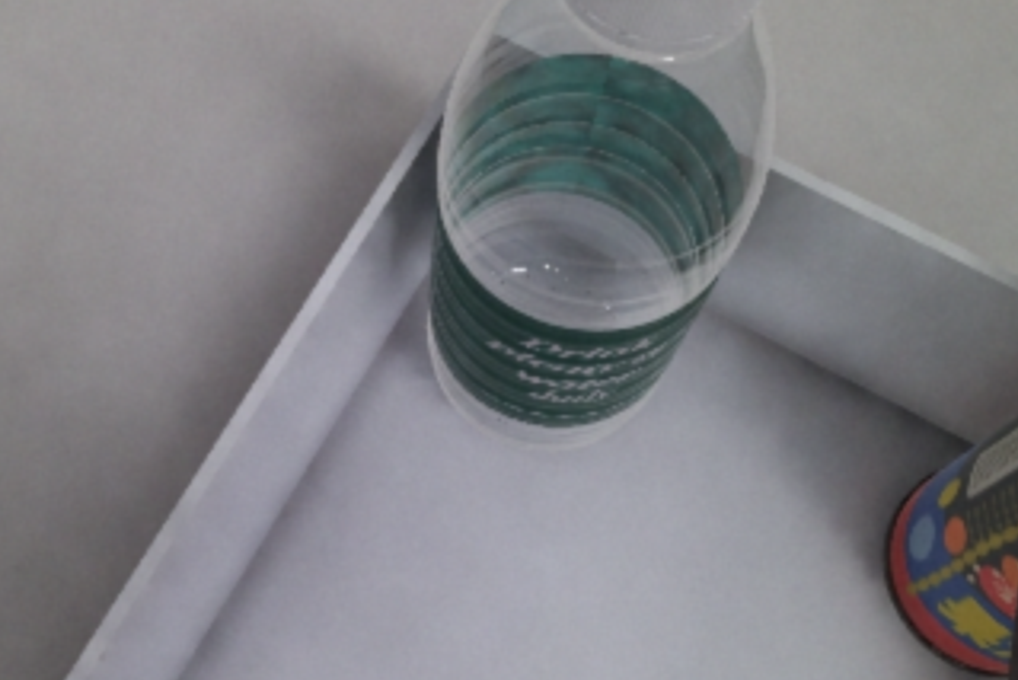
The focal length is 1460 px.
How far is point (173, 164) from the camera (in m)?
0.40
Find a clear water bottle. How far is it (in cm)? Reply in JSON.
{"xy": [556, 170], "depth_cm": 23.6}
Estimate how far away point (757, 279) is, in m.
0.36
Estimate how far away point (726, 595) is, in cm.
36.0
